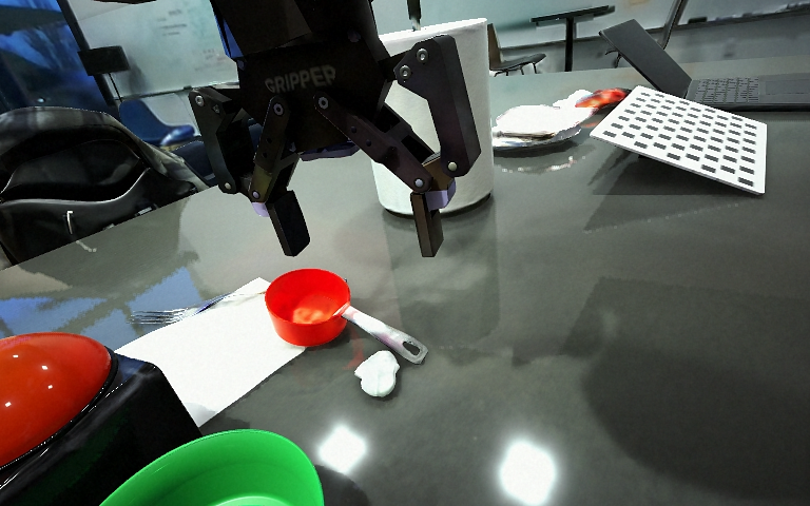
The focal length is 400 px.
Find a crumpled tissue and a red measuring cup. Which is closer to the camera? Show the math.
Crumpled tissue: pixel (371, 371), depth ~ 29.2 cm
Red measuring cup: pixel (317, 306), depth ~ 37.8 cm
Depths: 29.2 < 37.8
Closer to the camera: crumpled tissue
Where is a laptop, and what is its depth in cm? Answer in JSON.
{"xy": [762, 92], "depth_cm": 78.2}
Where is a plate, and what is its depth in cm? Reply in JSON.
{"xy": [523, 137], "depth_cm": 71.3}
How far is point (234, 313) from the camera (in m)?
0.406
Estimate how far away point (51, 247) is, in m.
0.686
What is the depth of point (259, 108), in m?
0.207
